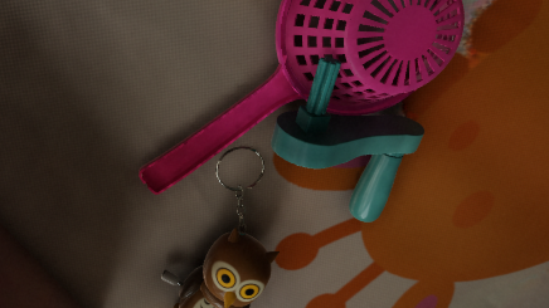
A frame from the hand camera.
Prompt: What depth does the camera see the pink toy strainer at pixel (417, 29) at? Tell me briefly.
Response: Roughly 170 millimetres from the viewpoint.

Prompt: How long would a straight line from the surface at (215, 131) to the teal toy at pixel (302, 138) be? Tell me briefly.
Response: approx 42 millimetres

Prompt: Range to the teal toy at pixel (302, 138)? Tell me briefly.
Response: 175 millimetres from the camera.

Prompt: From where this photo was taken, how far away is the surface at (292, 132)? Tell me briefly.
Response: 177 millimetres or so.

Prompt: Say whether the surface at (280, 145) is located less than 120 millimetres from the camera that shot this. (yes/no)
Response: No

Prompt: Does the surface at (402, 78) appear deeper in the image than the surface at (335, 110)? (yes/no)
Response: No

